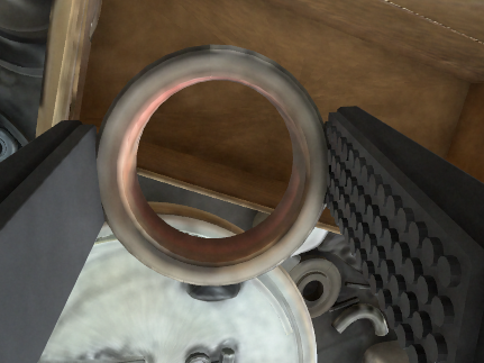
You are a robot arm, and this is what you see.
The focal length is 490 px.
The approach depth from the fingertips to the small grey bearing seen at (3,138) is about 12 cm.
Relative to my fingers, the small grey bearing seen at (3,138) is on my left.
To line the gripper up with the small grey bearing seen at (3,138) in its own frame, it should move 9 cm left and 3 cm down.
